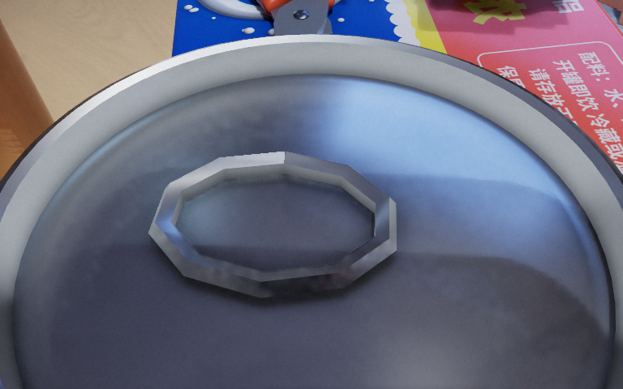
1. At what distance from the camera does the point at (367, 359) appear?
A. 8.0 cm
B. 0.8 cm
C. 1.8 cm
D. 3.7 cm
D. 3.7 cm
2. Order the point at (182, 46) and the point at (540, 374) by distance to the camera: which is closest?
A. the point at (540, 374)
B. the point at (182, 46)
A. the point at (540, 374)
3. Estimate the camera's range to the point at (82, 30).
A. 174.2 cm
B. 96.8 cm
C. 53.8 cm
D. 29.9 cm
C. 53.8 cm
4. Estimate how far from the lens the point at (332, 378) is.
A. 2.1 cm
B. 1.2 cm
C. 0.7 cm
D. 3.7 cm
D. 3.7 cm
